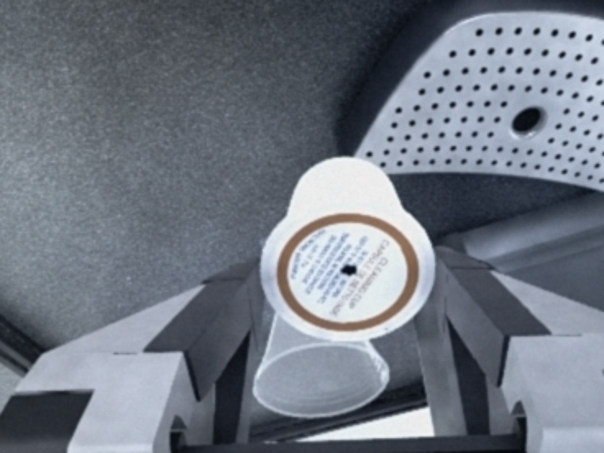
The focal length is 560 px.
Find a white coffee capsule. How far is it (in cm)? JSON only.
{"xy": [356, 271], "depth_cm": 16.6}
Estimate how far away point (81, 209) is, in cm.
34.8
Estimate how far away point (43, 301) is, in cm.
40.5
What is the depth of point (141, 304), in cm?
42.1
